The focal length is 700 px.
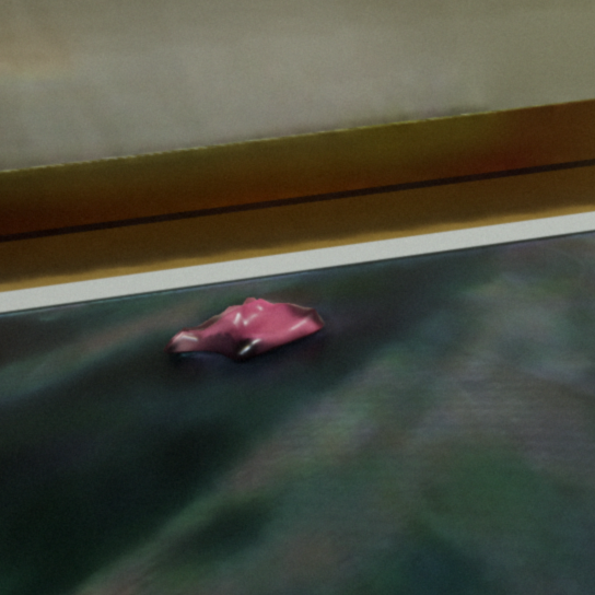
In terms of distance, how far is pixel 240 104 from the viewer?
516 millimetres

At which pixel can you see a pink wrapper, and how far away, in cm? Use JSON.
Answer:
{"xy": [275, 325], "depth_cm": 26.7}

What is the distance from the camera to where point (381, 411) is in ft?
0.690

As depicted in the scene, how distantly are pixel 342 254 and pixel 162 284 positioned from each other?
0.096 m

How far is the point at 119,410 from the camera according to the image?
0.227m

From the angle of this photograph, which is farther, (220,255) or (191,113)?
(191,113)

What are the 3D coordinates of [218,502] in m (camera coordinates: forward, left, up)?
(0.175, 0.020, -0.051)

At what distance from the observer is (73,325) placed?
310 mm

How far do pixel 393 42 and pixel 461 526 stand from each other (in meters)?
0.434

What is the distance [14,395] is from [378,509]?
145 mm

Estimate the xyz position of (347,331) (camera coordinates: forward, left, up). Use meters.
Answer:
(0.272, -0.019, -0.013)

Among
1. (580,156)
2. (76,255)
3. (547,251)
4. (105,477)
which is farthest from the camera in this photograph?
(580,156)

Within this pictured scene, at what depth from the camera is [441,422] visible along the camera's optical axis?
20.1 cm

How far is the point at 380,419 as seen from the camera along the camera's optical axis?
206 mm

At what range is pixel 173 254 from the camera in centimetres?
41.0

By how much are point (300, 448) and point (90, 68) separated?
0.388m

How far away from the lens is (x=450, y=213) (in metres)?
0.436

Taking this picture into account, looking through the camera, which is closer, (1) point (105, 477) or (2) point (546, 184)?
(1) point (105, 477)
